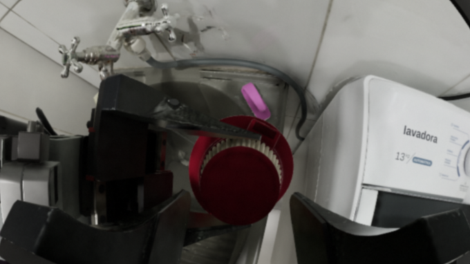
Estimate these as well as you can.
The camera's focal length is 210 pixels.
Advance the TCP 30 inches along its approach direction: would it remain short of the hose at (258,66)? (Y/N) N
how far till the fingertips are even with the tap handle at (66,58)
Measure in inches. About 4.5 inches along the axis.
Project the fingertip-to-chrome tap at (136,0) vector onto the approach axis: how long is it in inches? 10.2 inches ahead.
The pink scrub brush at (254,99) closer than 5.6 inches to the fingertips? (Y/N) N
How deep is pixel (366,88) relative to the fingertips, in the gripper's pointing direction in inches? 7.7 inches along the approach axis.
pixel (238,45) less than 20 inches from the end effector fingertips
(Y/N) Y
Which direction, left or right, aligns the end effector with the tap handle at (66,58)? Left, no doubt.
